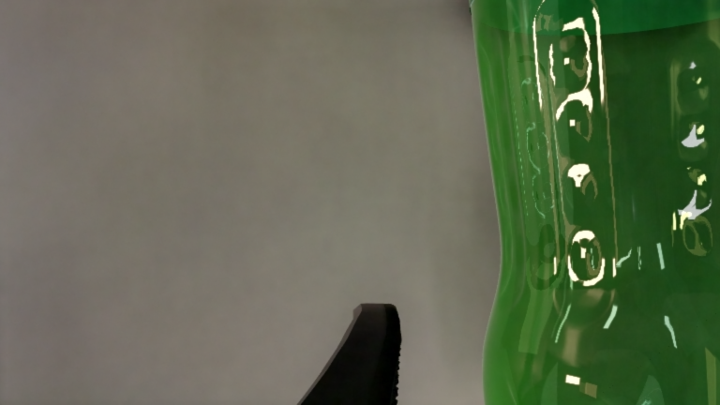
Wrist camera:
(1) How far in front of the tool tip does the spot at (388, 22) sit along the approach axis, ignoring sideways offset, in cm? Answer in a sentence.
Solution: In the pointing direction, the distance still to close between the jaws and the spot at (388, 22) is 7.4 centimeters.
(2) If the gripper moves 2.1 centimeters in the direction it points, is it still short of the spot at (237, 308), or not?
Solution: yes
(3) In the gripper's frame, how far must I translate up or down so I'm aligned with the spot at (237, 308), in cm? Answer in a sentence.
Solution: The up/down move of the end effector in its own frame that lines it up with the spot at (237, 308) is 2.1 centimeters down.
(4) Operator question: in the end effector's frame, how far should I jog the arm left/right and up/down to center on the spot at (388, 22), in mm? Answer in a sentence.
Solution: To center the spot at (388, 22) on the tool axis, the gripper moves 47 millimeters left and 36 millimeters up.
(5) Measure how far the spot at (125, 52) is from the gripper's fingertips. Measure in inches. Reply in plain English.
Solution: Straight-line range from the fingertips to the spot at (125, 52): 5.0 inches.
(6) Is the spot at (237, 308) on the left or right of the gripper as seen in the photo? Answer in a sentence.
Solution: To grasp the spot at (237, 308), the jaws have to slide left.
